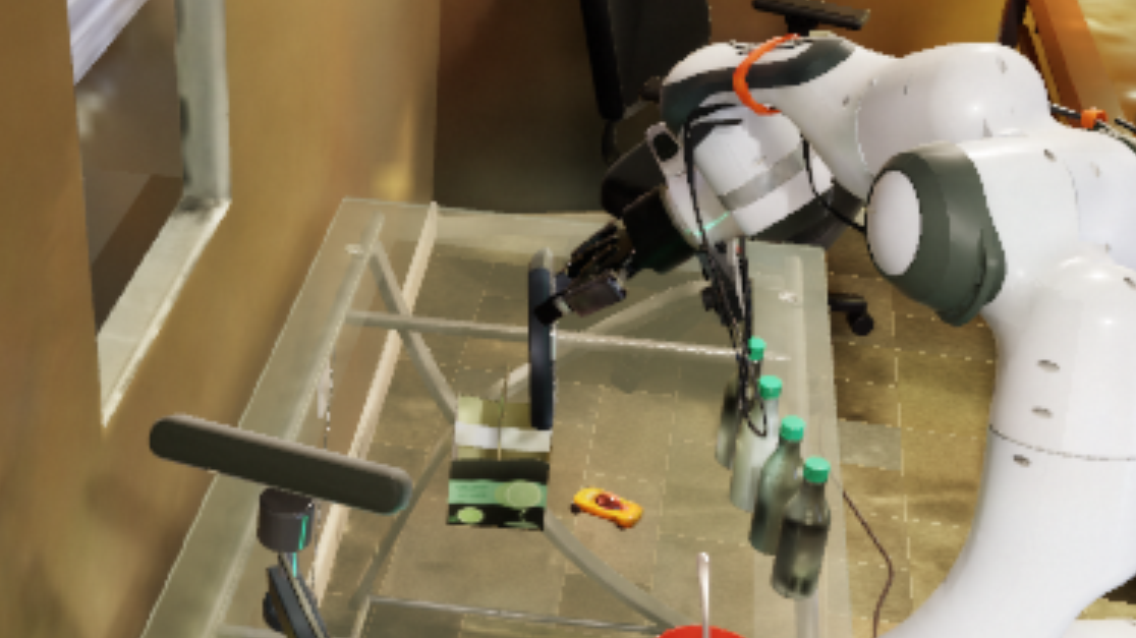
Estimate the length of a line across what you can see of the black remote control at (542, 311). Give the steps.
True size: about 19.5 cm
Opposite edges: (542, 248), (542, 430)
Size in the image = 430 - 248 = 182 px
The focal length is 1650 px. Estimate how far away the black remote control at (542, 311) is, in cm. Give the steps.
Depth = focal length * true size / size in the image = 1650 * 19.5 / 182 = 176.8 cm
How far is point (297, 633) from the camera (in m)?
1.056
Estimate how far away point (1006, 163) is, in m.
1.051
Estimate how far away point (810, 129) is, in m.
1.270
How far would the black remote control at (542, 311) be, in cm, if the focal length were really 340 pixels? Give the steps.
Depth = focal length * true size / size in the image = 340 * 19.5 / 182 = 36.4 cm
